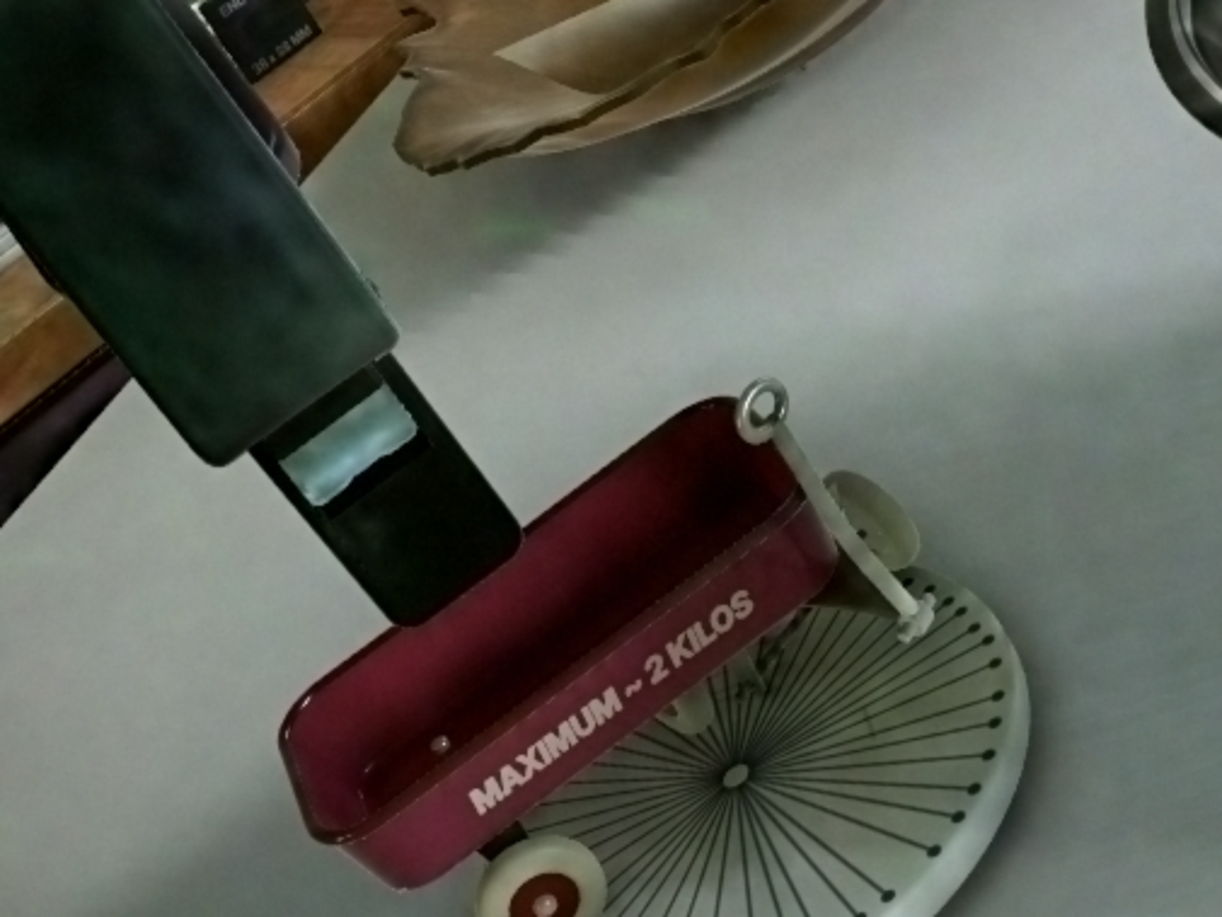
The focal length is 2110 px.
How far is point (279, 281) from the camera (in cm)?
23.7
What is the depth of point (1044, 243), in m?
0.462
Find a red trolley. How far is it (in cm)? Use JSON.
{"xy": [673, 506], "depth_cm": 37.4}
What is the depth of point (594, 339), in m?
0.538
